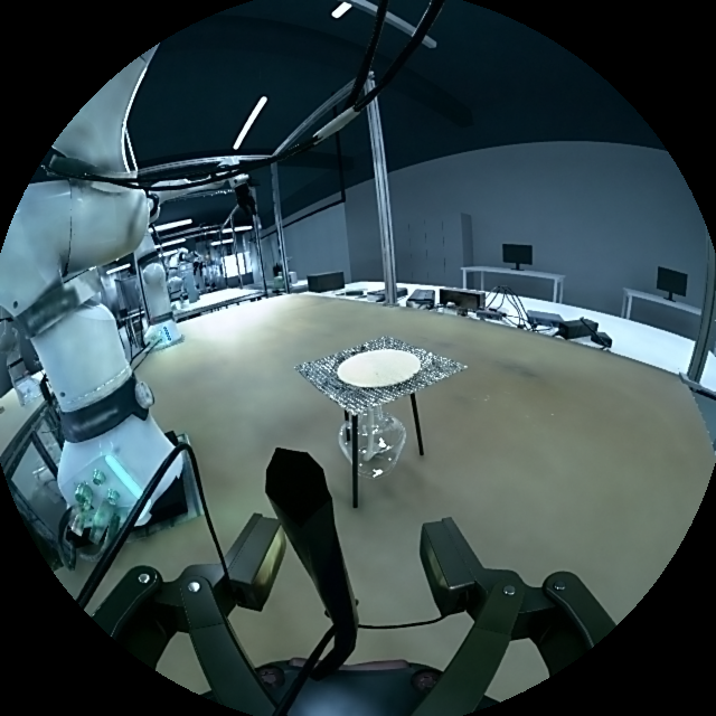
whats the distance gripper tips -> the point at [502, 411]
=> 339 mm
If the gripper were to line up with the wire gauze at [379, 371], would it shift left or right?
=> Right
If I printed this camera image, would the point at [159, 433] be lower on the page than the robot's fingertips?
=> No
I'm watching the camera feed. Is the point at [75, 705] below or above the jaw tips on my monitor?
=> Below
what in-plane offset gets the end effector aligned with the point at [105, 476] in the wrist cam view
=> 275 mm to the left, 41 mm down
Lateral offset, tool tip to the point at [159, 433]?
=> 254 mm to the left
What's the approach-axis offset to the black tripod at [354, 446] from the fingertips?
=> 106 mm
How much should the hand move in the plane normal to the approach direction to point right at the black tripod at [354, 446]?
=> 1 mm to the left, 10 mm up
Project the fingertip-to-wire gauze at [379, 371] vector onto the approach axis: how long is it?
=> 119 mm
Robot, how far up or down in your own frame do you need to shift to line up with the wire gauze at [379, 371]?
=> 78 mm up
